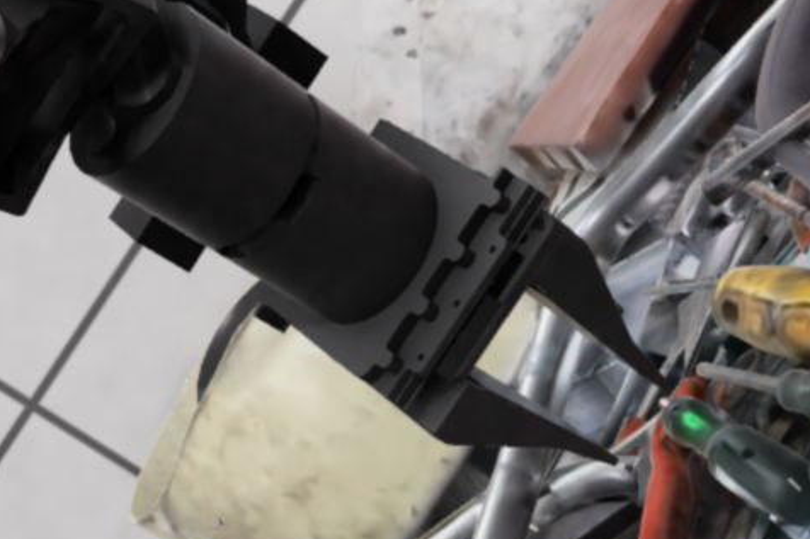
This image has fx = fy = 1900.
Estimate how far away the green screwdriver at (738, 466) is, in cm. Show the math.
Actual size ≈ 2.4 cm
Edge pixels: (727, 487), (757, 432)
Size in pixels = √((757 - 727)² + (487 - 432)²) = 63 px
Depth = focal length × actual size / size in pixels = 1900 × 2.4 / 63 = 72.4 cm
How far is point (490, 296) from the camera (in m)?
0.591
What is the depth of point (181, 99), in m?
0.531
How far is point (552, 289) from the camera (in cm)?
60.0
